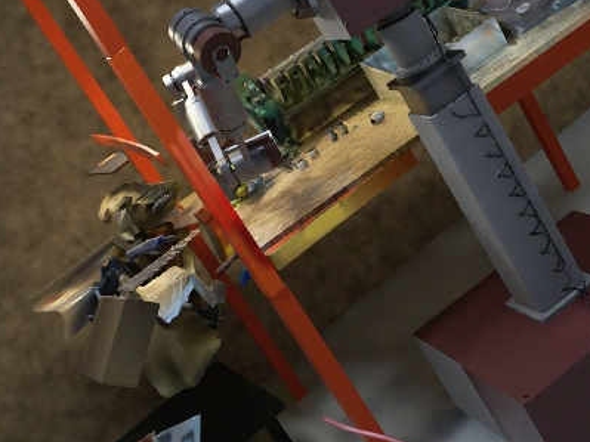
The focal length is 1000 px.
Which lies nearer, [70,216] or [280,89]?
[280,89]

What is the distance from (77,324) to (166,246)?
18.95 inches

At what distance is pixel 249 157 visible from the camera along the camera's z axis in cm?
232.3

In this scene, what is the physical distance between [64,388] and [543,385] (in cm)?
180.4

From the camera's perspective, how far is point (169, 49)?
3.409 m

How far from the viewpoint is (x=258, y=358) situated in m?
3.637

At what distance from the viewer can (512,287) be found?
241.4 centimetres

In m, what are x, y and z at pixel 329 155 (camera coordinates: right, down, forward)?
(0.092, -0.177, 2.699)

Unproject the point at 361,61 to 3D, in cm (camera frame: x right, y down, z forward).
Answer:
(19.5, -46.8, 290.3)

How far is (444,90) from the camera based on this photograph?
2.186 meters

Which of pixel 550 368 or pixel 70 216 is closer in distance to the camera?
pixel 550 368

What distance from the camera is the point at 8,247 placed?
127.96 inches

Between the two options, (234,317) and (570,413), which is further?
(234,317)

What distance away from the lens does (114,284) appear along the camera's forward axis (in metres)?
2.535

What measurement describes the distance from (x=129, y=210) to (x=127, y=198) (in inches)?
1.57

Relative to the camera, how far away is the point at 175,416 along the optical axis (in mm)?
3310

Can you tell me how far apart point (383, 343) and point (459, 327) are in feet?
2.841
